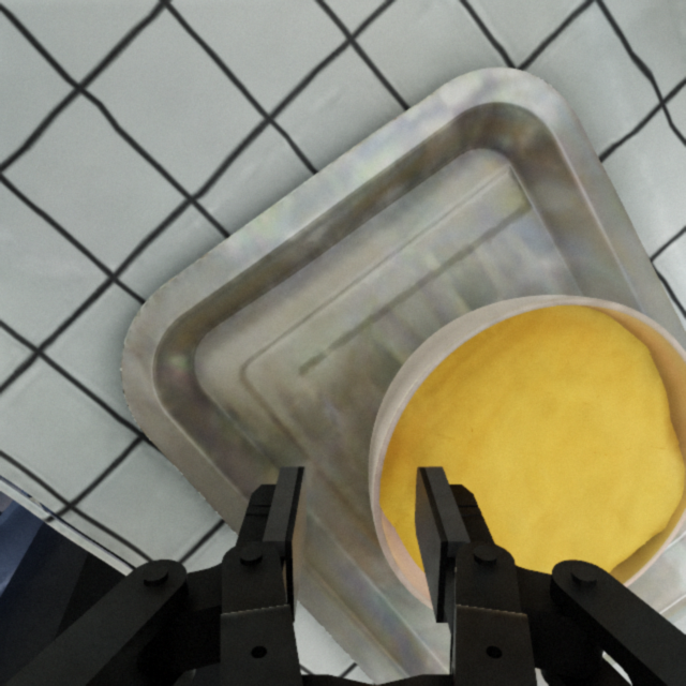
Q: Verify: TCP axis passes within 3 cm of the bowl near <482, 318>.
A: No
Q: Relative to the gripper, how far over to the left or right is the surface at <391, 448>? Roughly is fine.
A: I'd say 1 cm right.
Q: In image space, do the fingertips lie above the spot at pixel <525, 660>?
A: Yes.
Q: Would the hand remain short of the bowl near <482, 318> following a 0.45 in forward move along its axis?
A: Yes
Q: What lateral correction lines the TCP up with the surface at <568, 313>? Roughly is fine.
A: About 7 cm right.
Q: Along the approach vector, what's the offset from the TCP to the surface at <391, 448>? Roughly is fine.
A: Something like 3 cm.
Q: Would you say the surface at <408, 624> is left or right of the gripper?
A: Right.
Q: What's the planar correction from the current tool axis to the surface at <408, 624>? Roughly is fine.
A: Shift 2 cm right and 10 cm down.
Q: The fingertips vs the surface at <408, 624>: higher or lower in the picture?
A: The fingertips are higher in the picture.
